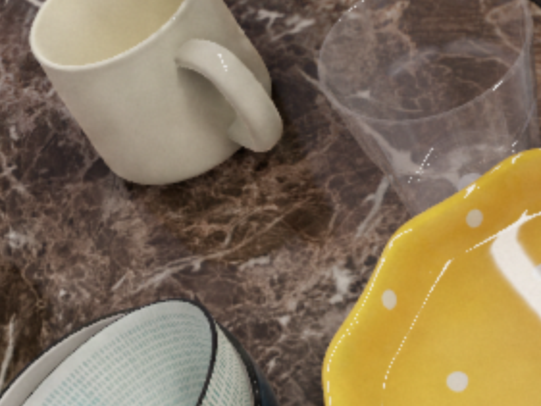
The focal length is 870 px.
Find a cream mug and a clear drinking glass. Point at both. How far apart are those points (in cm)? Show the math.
Cream mug: at (129, 37), depth ~ 49.0 cm
Clear drinking glass: at (420, 66), depth ~ 38.3 cm
Difference in the image plane ~ 16.2 cm
Depth difference = 49.0 - 38.3 = 10.7 cm
Distance = sqrt(difference in the image plane**2 + depth difference**2) = sqrt(16.2**2 + 10.7**2) = 19.4 cm
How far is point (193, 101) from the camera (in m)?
0.423
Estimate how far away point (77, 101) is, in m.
0.417
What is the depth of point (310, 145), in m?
0.446
